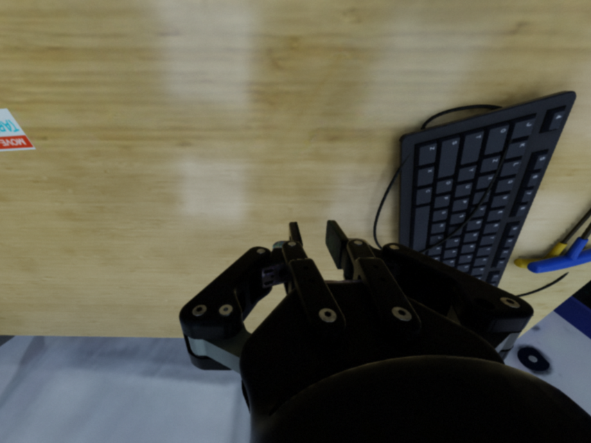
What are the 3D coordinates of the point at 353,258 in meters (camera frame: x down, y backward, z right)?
(0.020, -0.116, 0.029)

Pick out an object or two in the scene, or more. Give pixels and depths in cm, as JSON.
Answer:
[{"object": "black keyboard", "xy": [440, 167], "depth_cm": 22.7}]

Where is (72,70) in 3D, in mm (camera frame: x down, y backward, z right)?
(-134, -165, -199)

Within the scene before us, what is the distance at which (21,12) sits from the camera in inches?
5.62

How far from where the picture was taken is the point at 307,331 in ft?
0.241

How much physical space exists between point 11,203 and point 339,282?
401 mm

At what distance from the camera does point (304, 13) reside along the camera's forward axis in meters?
0.165

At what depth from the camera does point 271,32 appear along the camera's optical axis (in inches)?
6.65

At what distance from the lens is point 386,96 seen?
204mm

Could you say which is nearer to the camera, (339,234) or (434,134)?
(339,234)

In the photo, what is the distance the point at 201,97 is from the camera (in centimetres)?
18.8

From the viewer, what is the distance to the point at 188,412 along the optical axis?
22.34 inches

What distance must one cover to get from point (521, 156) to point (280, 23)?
253mm

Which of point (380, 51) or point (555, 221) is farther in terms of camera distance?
point (555, 221)

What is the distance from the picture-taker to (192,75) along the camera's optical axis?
7.00 inches

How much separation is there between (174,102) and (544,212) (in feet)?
1.457

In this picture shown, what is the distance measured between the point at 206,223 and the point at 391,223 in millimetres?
242

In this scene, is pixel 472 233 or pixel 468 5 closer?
pixel 468 5
